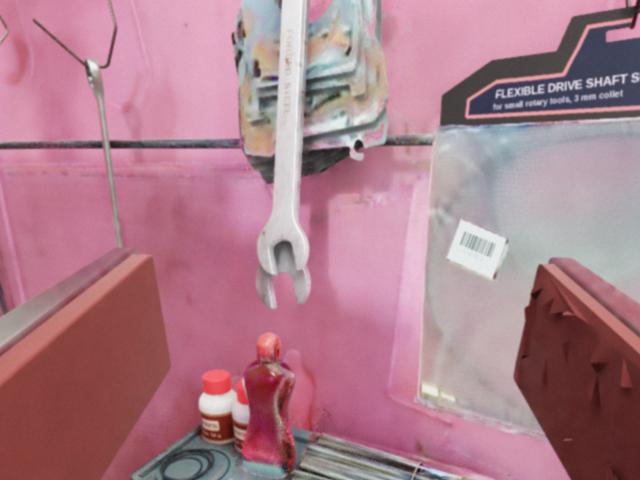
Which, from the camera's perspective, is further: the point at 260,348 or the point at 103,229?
the point at 103,229

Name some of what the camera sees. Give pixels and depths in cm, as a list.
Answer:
- engine gaskets (345, 117): 34.7 cm

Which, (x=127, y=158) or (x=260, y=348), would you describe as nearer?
(x=260, y=348)

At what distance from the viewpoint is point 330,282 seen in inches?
17.61

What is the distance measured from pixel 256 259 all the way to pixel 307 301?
2.70 inches

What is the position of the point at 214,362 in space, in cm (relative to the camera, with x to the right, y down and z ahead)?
(-12.3, 14.5, 52.5)

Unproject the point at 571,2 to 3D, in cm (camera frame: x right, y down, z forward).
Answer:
(16.6, -15.0, 34.5)

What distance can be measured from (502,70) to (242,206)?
0.259 meters

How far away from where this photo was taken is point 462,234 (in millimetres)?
337

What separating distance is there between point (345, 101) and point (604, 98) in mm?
158

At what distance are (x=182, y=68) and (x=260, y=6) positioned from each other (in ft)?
0.525

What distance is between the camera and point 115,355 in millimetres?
62

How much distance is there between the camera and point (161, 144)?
459mm

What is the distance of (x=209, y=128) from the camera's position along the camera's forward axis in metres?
0.486

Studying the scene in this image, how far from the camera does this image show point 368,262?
0.428 metres

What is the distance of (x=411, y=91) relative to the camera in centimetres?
39.7

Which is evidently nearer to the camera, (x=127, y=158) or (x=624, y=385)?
(x=624, y=385)

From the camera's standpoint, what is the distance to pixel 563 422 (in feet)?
0.192
